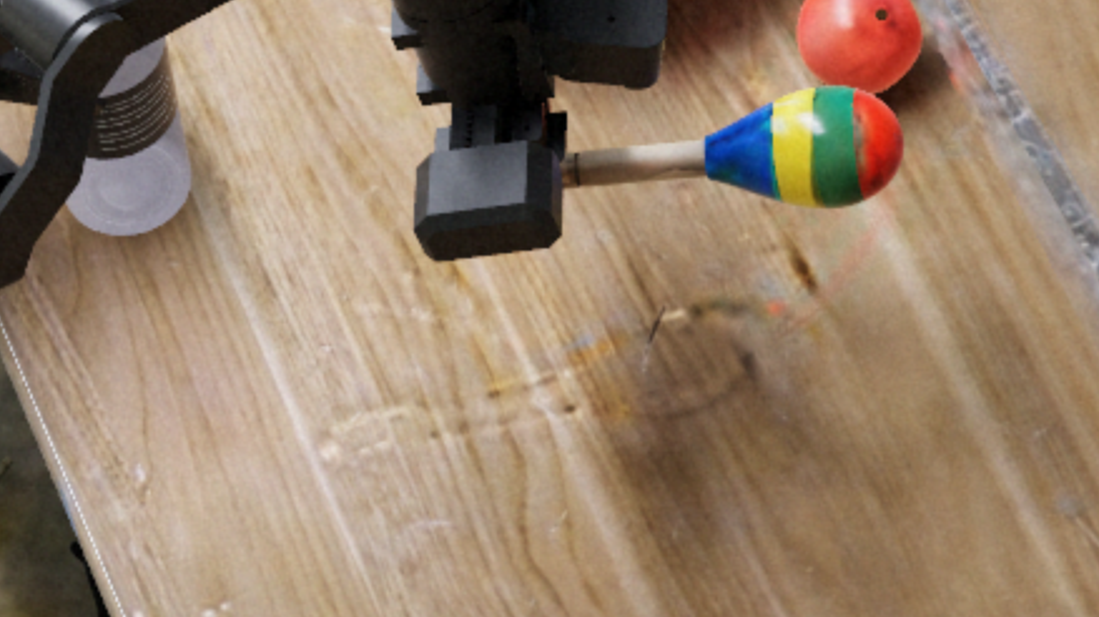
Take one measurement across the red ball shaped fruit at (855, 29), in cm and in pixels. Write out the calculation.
Physical size ≈ 5.7 cm
Edges: (800, 17), (920, 44)
Apparent size = √((920 - 800)² + (44 - 17)²) = 123 px
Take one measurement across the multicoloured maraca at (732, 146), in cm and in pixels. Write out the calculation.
Physical size ≈ 12.3 cm
Edges: (629, 146), (903, 146)
Apparent size = 903 - 629 = 274 px
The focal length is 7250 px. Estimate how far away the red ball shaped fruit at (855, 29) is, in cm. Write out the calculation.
Distance from the camera = focal length · physical size / apparent size = 7250 · 5.7 / 123 = 336.0 cm
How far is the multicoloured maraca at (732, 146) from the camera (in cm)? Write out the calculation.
Distance from the camera = focal length · physical size / apparent size = 7250 · 12.3 / 274 = 325.5 cm
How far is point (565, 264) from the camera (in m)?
3.35
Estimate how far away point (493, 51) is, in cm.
312.4
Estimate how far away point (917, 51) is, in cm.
337.5
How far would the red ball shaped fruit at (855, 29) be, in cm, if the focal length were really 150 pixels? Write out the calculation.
Distance from the camera = focal length · physical size / apparent size = 150 · 5.7 / 123 = 7.0 cm
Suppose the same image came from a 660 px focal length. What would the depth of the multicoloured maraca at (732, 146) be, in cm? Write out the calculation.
Distance from the camera = focal length · physical size / apparent size = 660 · 12.3 / 274 = 29.6 cm
